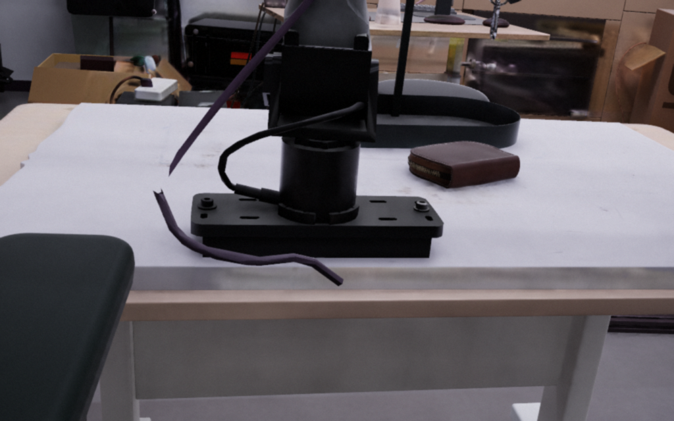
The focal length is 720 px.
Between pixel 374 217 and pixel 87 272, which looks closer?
pixel 87 272

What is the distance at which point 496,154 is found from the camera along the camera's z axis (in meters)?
0.78

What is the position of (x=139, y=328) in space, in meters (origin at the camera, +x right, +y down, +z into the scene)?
(-0.279, 0.167, 1.011)

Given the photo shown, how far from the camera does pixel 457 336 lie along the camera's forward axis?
1.10 metres

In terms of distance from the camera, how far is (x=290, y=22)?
502 mm

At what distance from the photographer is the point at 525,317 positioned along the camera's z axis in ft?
3.61

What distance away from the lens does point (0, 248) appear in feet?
1.32

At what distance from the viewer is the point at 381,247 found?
56.9cm

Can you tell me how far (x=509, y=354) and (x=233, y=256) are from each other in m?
0.76

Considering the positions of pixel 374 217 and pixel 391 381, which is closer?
pixel 374 217

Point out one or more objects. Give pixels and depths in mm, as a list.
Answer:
- brown leather wallet (448, 163): 737 mm

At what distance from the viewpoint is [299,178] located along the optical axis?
0.55 meters

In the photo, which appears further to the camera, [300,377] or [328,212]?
[300,377]

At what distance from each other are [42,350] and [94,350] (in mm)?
22

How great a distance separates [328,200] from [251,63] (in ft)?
0.39

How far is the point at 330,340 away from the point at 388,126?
36.7 cm

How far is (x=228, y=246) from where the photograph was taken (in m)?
0.55

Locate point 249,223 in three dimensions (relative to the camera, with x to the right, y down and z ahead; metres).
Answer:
(-0.067, 0.010, 0.544)
